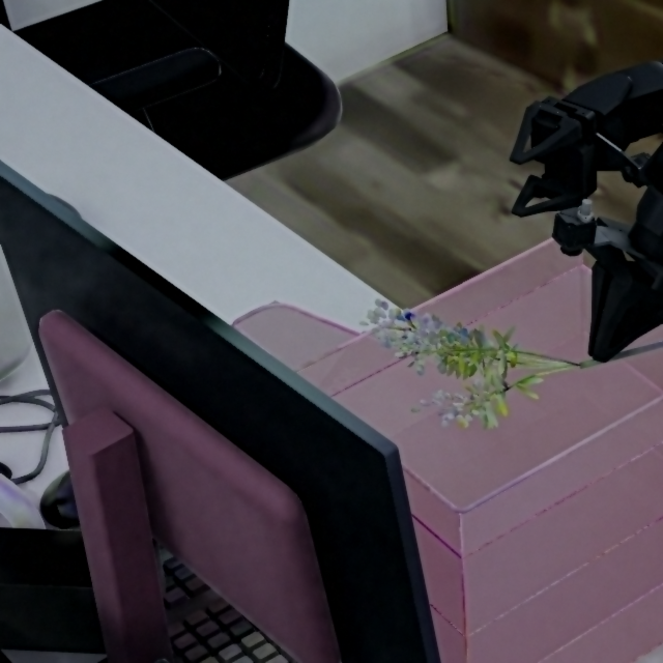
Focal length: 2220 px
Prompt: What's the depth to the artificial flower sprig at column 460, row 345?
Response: 1.75 m.

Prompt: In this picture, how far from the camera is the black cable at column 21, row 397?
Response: 2.27 m.

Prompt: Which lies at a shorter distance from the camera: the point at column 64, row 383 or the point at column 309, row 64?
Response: The point at column 64, row 383.

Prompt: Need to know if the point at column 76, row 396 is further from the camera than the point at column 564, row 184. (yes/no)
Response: No.

